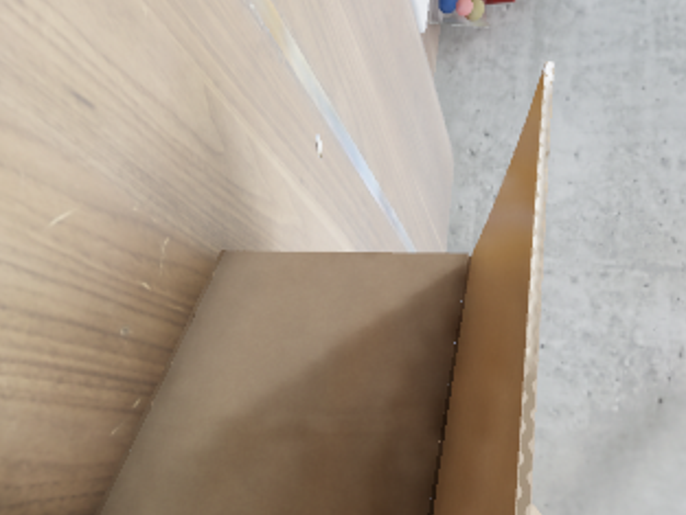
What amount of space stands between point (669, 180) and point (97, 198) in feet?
3.366

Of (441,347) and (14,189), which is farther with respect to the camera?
(441,347)

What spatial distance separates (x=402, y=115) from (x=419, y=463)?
0.573m

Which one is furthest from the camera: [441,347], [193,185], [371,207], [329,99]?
[371,207]

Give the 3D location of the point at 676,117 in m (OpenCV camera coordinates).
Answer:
(0.513, -0.219, 1.120)

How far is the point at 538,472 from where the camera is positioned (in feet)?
3.295

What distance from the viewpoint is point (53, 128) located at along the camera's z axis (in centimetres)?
23.1

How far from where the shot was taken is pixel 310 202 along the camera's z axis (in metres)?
0.496

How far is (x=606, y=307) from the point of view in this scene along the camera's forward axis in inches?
41.51

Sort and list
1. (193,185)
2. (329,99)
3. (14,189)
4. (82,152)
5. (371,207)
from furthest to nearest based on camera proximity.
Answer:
(371,207) > (329,99) > (193,185) > (82,152) > (14,189)

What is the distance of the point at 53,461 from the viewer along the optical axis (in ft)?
0.782

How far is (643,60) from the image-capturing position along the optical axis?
45.81 inches

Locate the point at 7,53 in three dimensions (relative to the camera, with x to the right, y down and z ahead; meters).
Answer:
(-0.112, -0.068, 0.209)

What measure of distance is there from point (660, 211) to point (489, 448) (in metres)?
1.001

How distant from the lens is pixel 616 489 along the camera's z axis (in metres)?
0.974

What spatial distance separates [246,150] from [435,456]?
0.211 m

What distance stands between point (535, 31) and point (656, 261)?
459mm

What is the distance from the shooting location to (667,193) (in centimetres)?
108.5

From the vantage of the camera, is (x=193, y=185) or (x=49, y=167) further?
(x=193, y=185)

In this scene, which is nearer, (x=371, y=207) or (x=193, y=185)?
(x=193, y=185)

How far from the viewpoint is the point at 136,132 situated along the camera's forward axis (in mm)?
281

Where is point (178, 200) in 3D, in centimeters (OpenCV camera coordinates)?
(-8.1, -2.8, 31.7)

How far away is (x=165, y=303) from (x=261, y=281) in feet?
0.175
